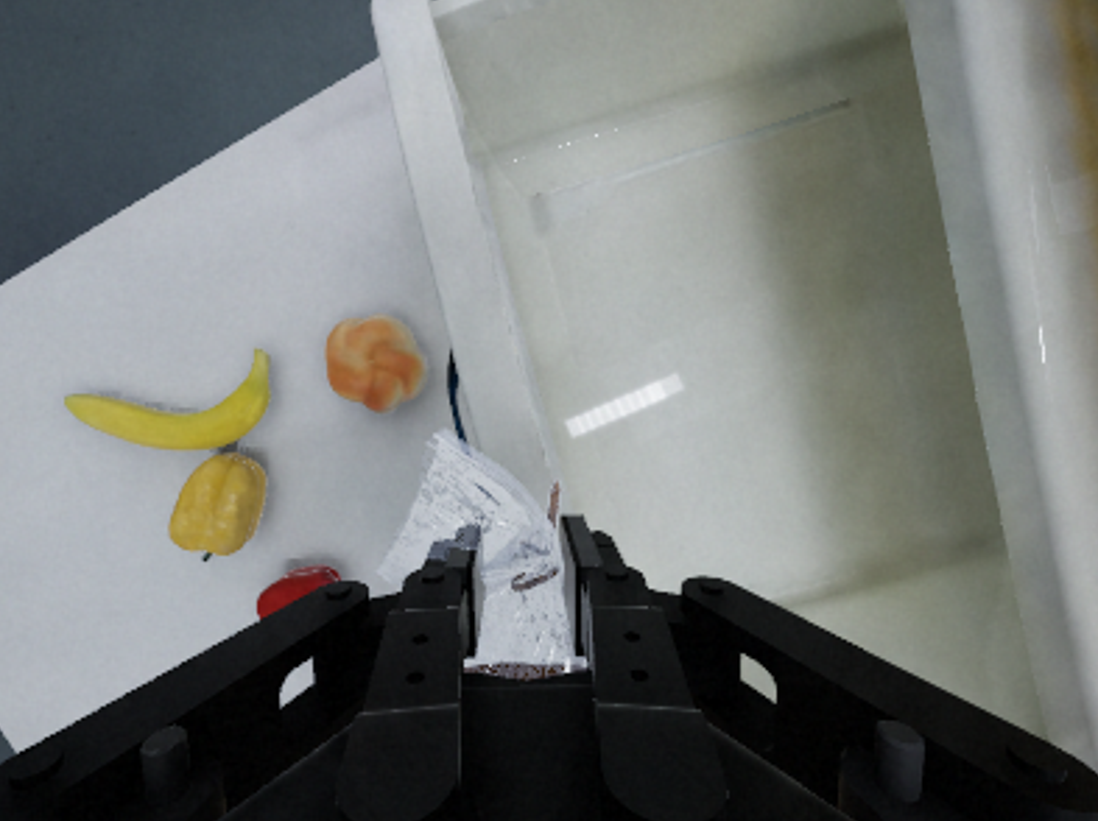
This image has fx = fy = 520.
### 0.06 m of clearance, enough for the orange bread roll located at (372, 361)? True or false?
false

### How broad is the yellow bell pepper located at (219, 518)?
roughly 0.072 m

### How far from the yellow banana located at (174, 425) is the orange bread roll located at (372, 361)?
roughly 0.195 m

